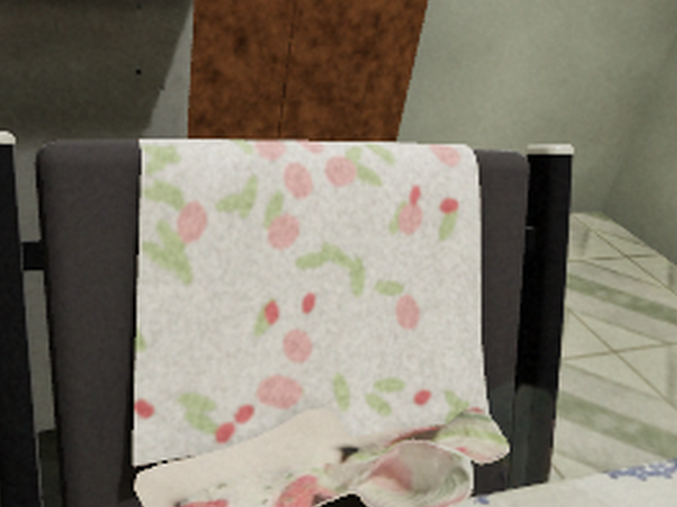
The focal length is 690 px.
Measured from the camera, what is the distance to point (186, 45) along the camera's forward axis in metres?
0.513

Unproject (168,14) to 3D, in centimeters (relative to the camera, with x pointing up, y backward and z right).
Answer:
(16.8, -49.5, -12.0)

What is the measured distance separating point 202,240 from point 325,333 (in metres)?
0.095

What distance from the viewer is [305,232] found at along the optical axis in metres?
0.402

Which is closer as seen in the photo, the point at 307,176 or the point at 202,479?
the point at 202,479

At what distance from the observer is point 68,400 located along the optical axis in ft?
1.218

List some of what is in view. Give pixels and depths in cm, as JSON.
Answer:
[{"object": "chair", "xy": [106, 202], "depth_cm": 36.6}, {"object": "pink floral cloth", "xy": [248, 268], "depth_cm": 39.3}]

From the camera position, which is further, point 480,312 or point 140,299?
point 480,312

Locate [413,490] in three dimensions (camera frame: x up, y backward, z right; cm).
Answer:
(-12.5, -36.0, 3.9)

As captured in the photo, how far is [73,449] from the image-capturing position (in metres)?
0.375

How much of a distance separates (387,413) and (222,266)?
0.462ft

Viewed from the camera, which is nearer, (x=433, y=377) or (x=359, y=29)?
(x=433, y=377)

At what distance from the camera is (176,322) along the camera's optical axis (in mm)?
379

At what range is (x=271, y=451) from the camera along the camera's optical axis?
1.279ft

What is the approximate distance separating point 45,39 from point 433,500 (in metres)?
0.379

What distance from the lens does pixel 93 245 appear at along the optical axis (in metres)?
0.366

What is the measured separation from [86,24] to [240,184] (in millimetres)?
184

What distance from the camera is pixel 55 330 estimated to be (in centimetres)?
36.6
